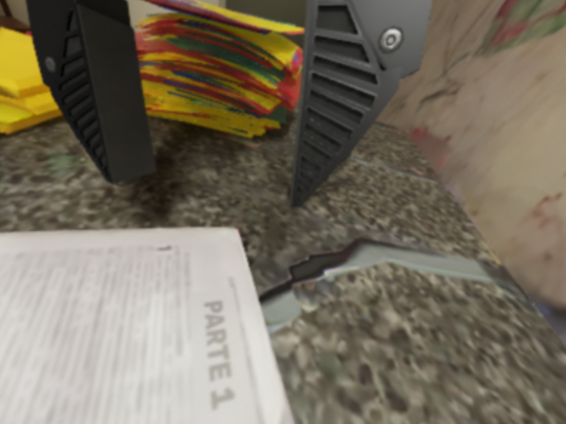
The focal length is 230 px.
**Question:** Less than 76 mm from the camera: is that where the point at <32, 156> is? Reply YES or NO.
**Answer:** NO

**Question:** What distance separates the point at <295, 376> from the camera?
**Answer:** approximately 122 mm

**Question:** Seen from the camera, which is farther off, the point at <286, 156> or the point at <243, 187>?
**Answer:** the point at <286, 156>

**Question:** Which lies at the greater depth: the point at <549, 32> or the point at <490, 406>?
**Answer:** the point at <549, 32>

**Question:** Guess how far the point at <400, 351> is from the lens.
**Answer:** approximately 150 mm

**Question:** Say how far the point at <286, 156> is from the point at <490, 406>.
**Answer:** approximately 259 mm

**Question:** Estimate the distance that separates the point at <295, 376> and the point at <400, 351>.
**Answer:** approximately 70 mm

